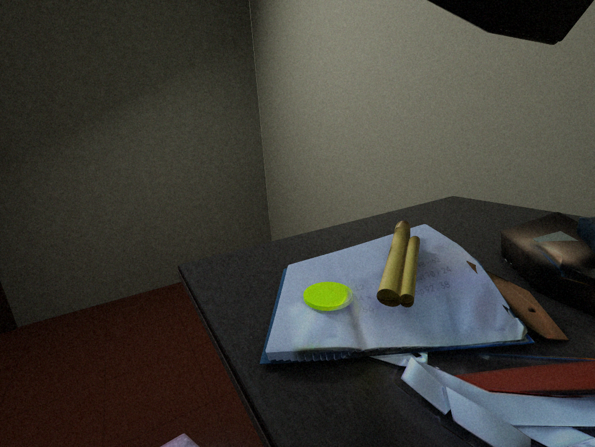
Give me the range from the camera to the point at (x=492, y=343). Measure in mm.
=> 367
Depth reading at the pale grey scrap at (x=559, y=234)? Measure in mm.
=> 579
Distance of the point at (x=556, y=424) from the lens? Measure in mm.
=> 273
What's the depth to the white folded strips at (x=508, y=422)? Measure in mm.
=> 276
